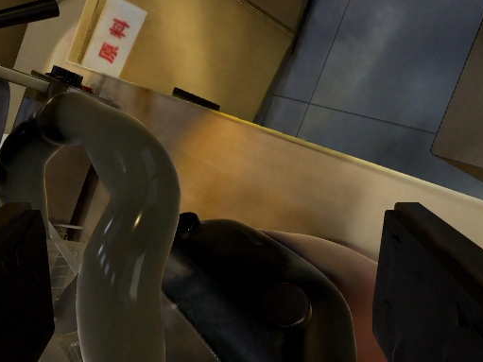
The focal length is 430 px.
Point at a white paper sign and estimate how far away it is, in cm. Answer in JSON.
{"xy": [120, 34], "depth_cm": 108.4}
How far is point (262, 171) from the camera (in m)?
0.446
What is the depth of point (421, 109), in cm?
106.8
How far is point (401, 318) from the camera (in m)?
0.063
